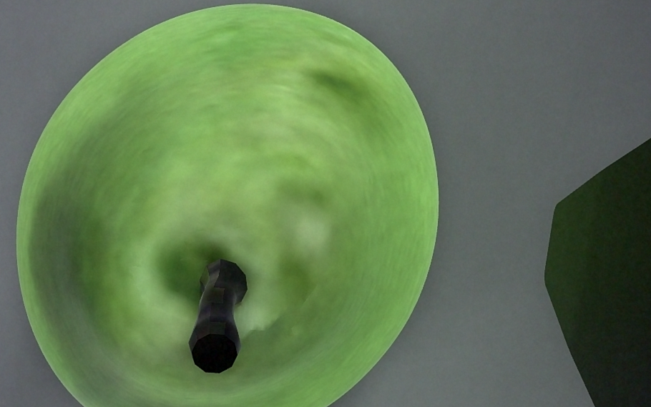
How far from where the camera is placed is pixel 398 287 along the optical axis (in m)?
0.116

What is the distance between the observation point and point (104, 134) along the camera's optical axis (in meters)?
0.109

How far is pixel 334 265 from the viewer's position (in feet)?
0.296

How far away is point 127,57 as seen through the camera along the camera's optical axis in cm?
12.7

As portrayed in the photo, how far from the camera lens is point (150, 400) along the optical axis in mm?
106

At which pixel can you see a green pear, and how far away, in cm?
[237, 285], 8.5 cm

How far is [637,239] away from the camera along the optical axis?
0.077 metres

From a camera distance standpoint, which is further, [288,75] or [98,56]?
[98,56]

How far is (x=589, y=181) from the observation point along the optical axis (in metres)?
0.089

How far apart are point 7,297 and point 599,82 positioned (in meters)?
0.131

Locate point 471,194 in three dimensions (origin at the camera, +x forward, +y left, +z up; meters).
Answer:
(0.175, -0.031, 0.002)

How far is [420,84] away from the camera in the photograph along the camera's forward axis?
17.8cm

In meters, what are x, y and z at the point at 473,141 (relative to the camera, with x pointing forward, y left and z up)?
(0.176, -0.031, 0.013)

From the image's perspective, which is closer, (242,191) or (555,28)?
(242,191)

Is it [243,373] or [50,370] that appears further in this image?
[50,370]

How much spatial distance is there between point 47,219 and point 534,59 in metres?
0.110

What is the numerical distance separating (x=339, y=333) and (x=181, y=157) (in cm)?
2.9

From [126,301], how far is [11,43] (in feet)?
0.363
